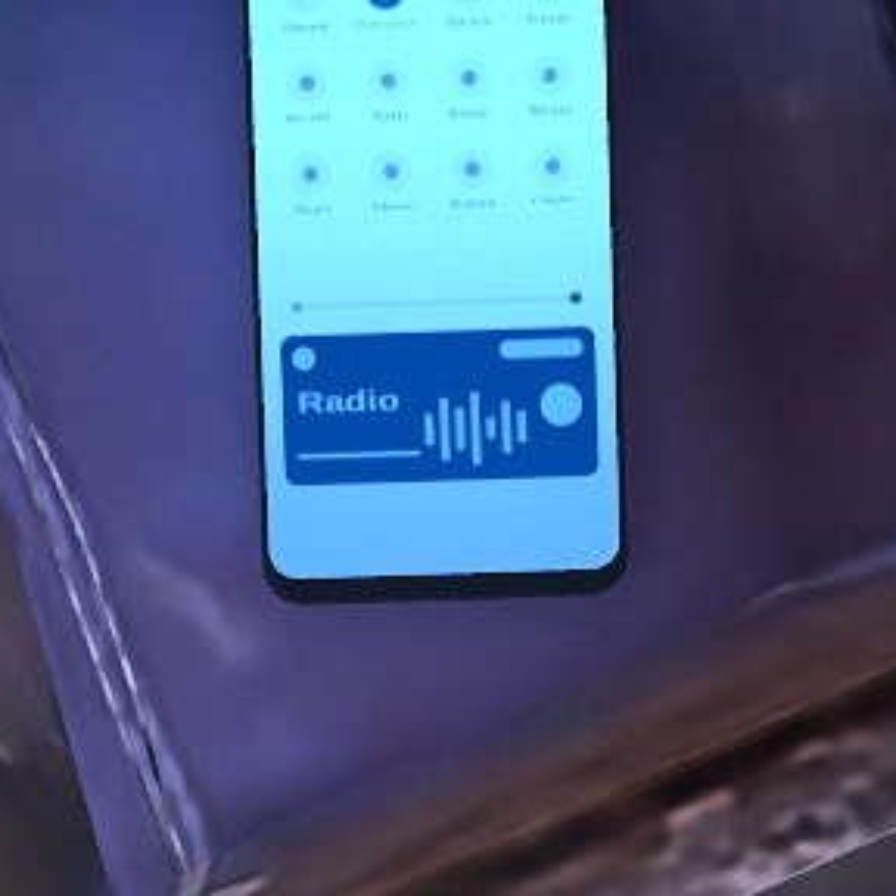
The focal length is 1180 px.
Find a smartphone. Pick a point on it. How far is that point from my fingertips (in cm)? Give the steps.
Where the fingertips would meet: pixel (494, 621), depth ~ 8.7 cm
Smartphone: pixel (505, 340), depth ~ 22.8 cm
Ahead = object depth - fingertip depth = 22.8 - 8.7 = 14.1 cm
Right of the fingertips ~ 0.9 cm
Down from the fingertips ~ -3.4 cm
Total distance = sqrt(ahead**2 + right**2 + down**2) = sqrt(14.1**2 + 0.9**2 + (-3.4)**2) = 14.5 cm
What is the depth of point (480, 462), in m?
0.23
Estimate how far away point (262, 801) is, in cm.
22.9
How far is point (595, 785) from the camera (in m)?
0.18
